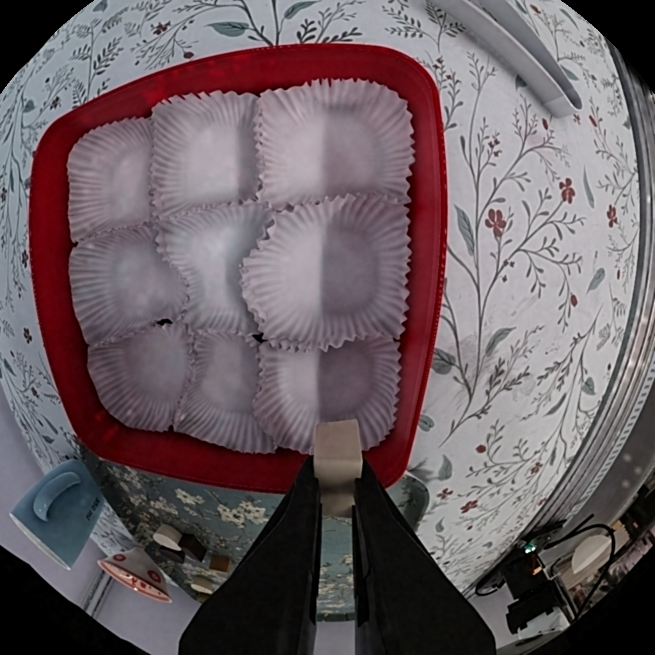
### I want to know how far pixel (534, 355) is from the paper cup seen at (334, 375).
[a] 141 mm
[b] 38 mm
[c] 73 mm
[a] 141 mm

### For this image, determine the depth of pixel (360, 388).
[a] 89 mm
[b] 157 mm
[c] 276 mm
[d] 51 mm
[b] 157 mm

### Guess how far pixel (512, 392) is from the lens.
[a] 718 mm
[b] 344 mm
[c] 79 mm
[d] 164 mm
[d] 164 mm

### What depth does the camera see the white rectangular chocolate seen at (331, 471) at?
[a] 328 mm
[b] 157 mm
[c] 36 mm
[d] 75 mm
[d] 75 mm

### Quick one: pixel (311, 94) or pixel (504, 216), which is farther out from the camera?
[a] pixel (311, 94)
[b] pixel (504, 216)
[b] pixel (504, 216)

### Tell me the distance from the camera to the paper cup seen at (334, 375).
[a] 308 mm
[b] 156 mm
[b] 156 mm

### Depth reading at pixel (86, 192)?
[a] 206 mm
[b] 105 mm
[b] 105 mm

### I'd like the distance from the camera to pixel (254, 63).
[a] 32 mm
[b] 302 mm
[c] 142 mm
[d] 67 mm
[d] 67 mm

